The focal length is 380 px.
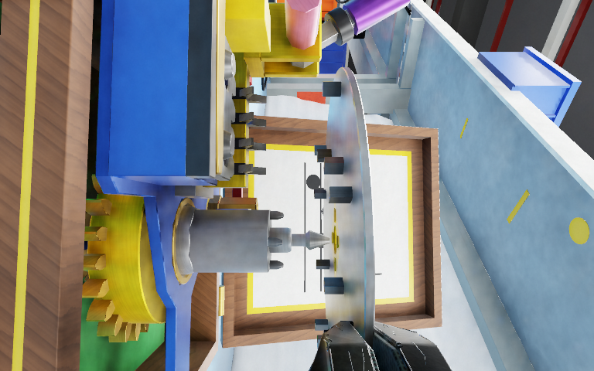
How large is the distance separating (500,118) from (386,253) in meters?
0.503

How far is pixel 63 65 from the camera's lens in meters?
0.079

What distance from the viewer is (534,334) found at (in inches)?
22.13

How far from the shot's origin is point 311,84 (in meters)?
1.188

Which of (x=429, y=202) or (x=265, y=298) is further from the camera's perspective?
(x=429, y=202)

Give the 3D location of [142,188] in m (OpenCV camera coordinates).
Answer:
(-0.044, 0.001, 0.107)

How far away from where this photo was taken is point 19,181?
78 millimetres

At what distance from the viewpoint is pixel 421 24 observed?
1.050m

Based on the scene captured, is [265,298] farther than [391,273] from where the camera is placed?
No

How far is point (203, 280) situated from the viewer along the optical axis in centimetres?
22.8

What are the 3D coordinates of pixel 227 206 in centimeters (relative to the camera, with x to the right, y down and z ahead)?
(-3.4, 1.0, 18.5)

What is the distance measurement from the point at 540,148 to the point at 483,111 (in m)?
0.190

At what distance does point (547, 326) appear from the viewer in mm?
535

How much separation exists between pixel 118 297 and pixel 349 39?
12.9 cm

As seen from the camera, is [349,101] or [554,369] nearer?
[349,101]

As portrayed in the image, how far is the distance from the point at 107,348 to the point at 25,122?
0.381ft

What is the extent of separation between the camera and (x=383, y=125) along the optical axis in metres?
0.277
